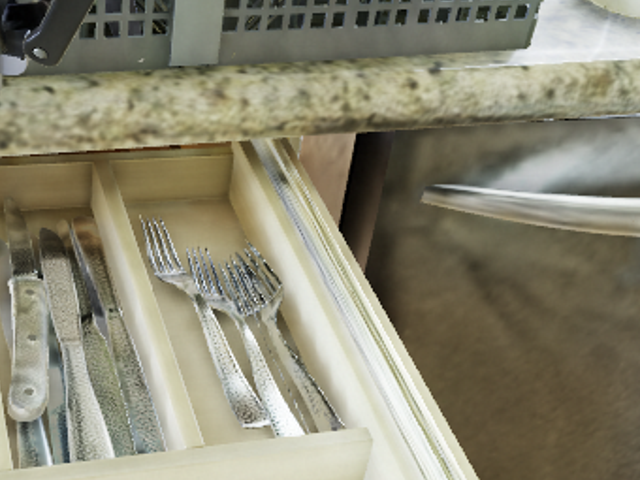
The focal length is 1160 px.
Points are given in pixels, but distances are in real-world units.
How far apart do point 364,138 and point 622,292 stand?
26.6 cm

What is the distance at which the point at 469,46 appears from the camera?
0.760 meters

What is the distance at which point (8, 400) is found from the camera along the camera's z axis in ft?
1.937

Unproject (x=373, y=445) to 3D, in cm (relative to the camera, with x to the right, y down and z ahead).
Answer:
(2.7, 10.4, 58.5)

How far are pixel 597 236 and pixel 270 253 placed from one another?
297 millimetres

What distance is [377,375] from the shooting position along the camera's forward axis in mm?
606

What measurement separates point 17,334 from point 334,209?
0.277m

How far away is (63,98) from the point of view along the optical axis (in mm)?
653

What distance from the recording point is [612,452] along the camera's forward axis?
1079 millimetres

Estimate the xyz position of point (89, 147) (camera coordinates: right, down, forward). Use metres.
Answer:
(-0.135, -0.054, 0.674)

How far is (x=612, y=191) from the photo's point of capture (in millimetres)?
872

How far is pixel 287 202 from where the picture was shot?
2.375 feet

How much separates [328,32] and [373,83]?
4.2 cm

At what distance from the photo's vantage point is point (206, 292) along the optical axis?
70.9cm
